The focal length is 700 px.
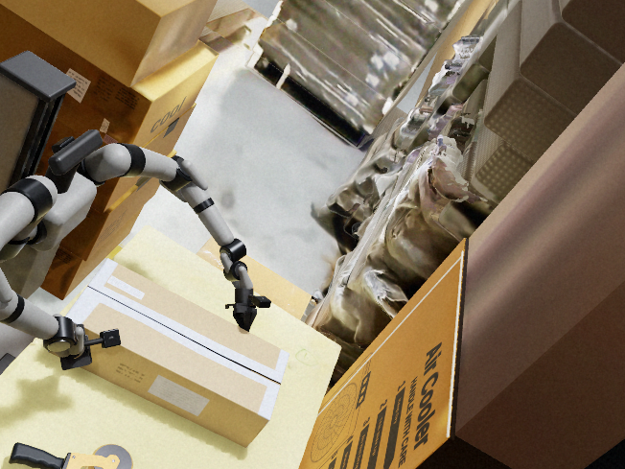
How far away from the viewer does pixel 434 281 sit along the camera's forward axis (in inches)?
73.06

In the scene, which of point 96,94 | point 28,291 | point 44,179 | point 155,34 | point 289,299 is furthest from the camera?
point 289,299

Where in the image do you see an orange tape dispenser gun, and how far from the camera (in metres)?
(102, 468), 1.670 metres

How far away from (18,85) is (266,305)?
2.887 feet

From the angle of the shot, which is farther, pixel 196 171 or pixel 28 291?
pixel 196 171

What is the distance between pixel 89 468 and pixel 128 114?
3.413 feet

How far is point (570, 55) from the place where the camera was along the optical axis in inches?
75.04

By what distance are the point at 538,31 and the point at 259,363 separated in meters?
1.29

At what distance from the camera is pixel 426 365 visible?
5.132 ft

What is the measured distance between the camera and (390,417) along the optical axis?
62.60 inches

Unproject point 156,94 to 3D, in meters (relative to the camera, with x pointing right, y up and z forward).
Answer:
(-0.474, 0.429, 2.169)

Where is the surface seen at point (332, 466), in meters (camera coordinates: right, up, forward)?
(0.051, -0.592, 1.785)

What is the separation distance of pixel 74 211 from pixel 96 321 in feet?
1.02

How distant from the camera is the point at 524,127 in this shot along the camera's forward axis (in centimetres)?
204.5

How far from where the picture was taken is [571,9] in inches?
72.75

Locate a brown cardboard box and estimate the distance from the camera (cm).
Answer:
(206, 383), 188.0 cm

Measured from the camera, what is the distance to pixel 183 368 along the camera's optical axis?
1.88 m

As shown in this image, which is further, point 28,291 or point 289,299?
point 289,299

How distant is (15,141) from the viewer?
5.320 ft
